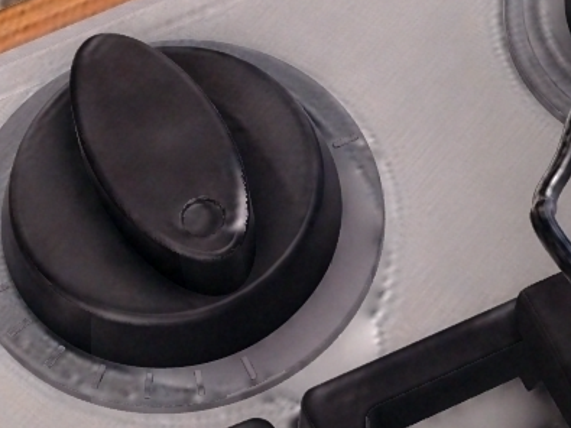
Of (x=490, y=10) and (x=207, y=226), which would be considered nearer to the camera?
(x=207, y=226)

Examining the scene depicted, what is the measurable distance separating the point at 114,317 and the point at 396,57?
0.062 m

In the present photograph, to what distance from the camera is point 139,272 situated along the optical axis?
40.8 cm

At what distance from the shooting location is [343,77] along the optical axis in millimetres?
436

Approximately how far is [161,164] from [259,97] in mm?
23

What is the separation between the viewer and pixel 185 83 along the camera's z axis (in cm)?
41.1

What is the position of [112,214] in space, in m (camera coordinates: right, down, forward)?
(-0.023, 0.000, 0.409)

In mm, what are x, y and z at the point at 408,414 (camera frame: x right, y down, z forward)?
(16, 27, 404)

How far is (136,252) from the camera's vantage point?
41.0 centimetres

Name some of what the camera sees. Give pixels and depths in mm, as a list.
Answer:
- stove knob (175, 226): 400 mm

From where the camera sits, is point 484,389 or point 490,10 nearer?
point 484,389

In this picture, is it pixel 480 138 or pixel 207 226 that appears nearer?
pixel 207 226

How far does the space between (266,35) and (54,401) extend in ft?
0.214

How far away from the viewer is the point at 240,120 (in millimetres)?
419

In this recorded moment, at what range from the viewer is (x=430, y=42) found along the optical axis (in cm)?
43.8

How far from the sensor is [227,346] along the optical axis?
0.410 metres

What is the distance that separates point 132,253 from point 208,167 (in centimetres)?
1.7

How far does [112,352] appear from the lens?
0.411 m
